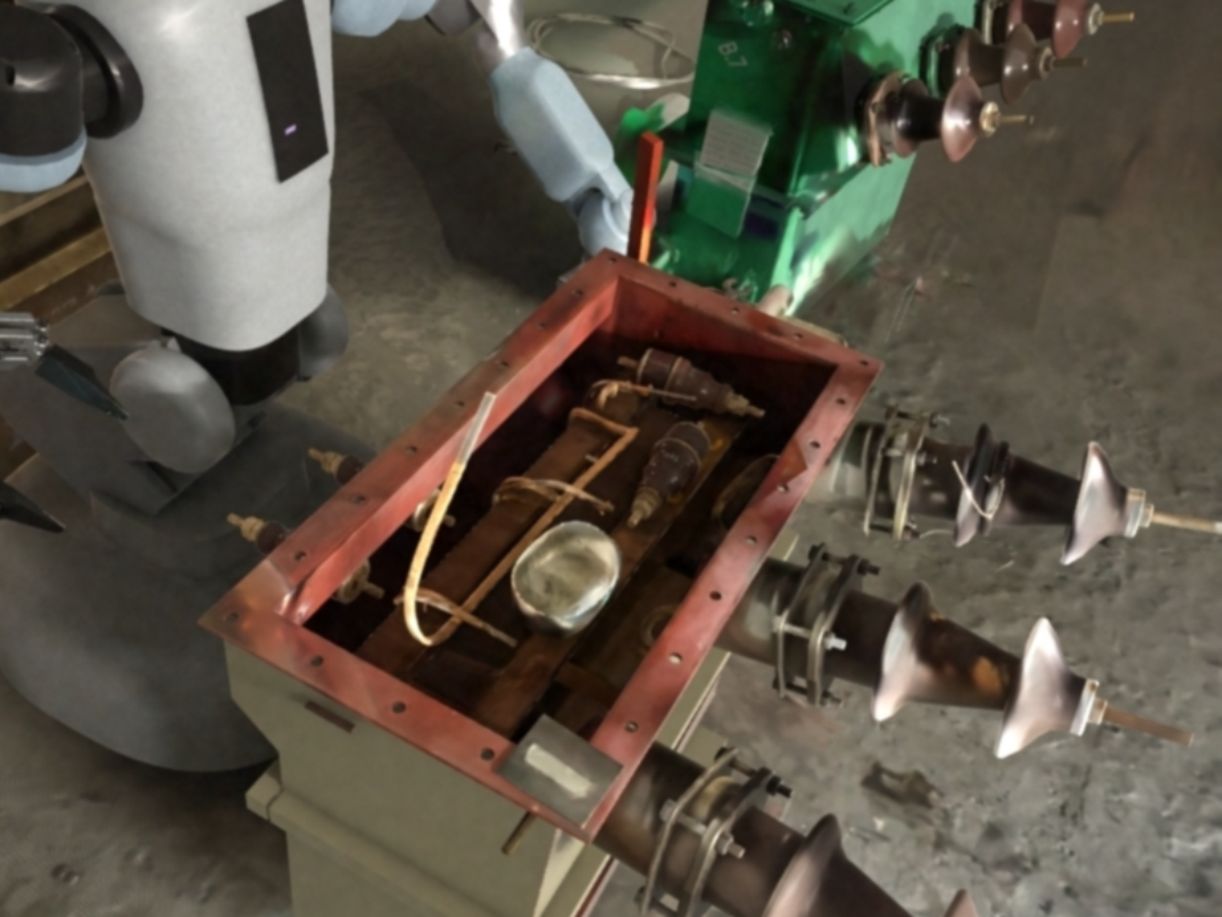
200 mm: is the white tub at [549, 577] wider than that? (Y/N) N
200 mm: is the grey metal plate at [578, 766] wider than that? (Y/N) N
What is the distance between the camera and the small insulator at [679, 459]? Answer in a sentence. The estimated depth of the small insulator at [679, 459] from the camera is 1137 mm.
